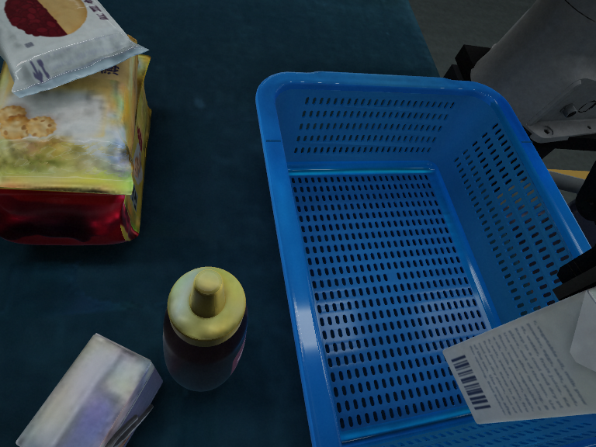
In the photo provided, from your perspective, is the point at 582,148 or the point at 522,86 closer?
the point at 522,86

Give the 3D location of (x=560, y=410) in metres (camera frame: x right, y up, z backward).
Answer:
(0.108, -0.076, -0.162)

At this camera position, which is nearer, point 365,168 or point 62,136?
point 62,136

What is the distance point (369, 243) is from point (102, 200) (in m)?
0.254

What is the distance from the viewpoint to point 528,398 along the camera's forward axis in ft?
0.578

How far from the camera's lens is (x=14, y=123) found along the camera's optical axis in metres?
0.267

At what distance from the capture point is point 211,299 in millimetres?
182

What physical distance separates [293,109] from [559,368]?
299 mm

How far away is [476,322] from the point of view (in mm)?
393

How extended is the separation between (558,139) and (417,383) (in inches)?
15.83

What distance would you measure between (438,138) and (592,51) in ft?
0.659

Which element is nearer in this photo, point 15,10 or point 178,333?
point 178,333

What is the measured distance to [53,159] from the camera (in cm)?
27.1

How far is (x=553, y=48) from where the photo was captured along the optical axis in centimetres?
46.3

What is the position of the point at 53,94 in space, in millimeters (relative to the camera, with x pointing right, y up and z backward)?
(-176, 93, -285)

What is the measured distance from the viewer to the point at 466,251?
43.0cm

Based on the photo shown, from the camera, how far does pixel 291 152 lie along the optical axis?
422 millimetres
